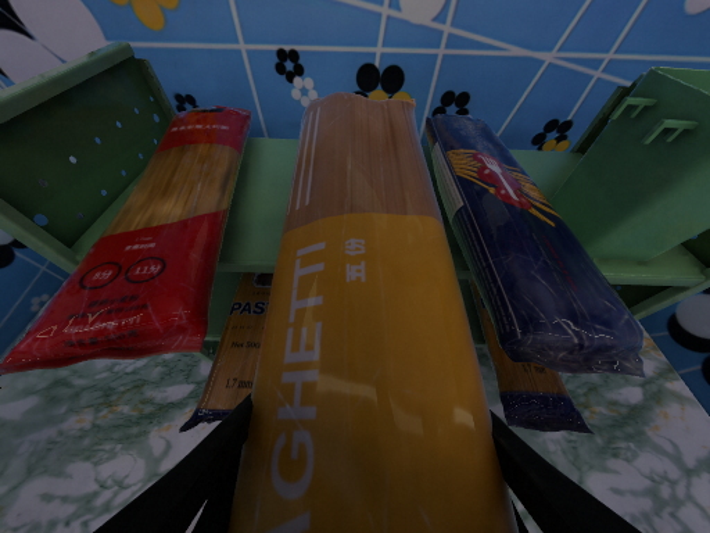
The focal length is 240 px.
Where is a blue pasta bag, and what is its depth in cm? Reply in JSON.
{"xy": [572, 303], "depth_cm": 12.4}
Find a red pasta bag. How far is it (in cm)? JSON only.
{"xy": [174, 250], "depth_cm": 14.7}
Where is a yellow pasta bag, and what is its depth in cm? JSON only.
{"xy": [408, 379], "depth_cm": 7.0}
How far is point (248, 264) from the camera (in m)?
0.181
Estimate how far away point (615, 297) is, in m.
0.130
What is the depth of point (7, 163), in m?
0.151
